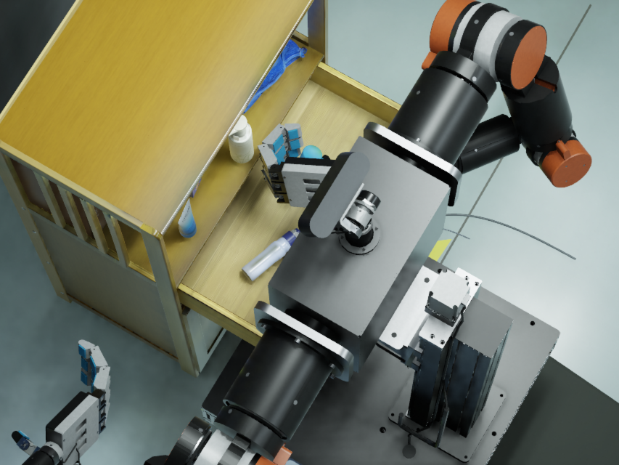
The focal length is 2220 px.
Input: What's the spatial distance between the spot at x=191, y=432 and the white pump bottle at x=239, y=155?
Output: 0.76 metres
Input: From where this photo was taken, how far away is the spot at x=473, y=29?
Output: 3.88 metres
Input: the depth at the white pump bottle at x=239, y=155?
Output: 4.28 metres
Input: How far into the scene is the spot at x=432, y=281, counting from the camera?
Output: 4.00 metres
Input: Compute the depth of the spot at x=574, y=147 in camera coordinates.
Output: 4.09 metres
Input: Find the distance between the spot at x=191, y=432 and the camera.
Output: 3.69 metres
